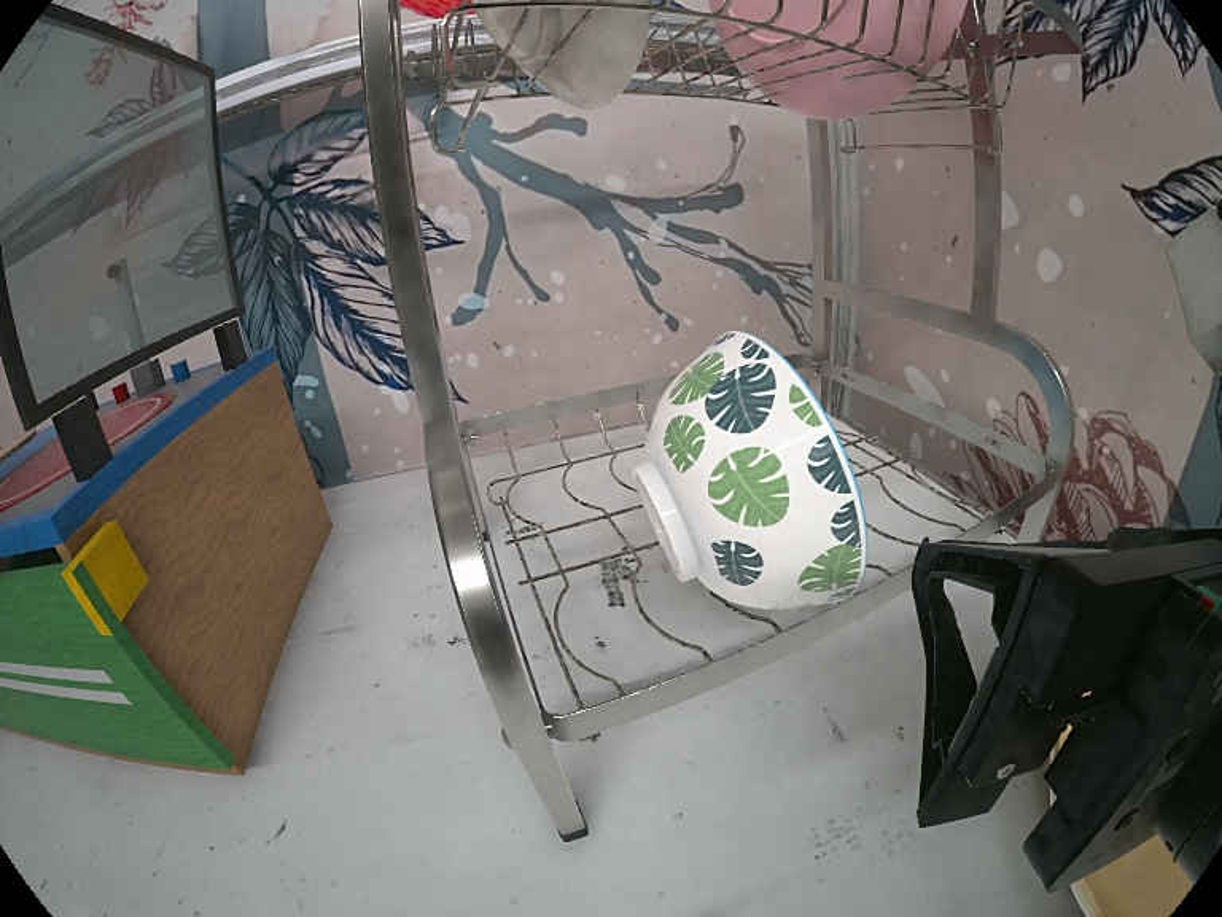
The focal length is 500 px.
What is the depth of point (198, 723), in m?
0.144
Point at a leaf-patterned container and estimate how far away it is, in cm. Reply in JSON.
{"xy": [745, 430], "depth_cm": 15.2}
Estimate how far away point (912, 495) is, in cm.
34.9
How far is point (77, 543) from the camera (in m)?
0.108
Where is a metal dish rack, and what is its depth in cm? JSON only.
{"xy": [479, 593], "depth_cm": 11.1}
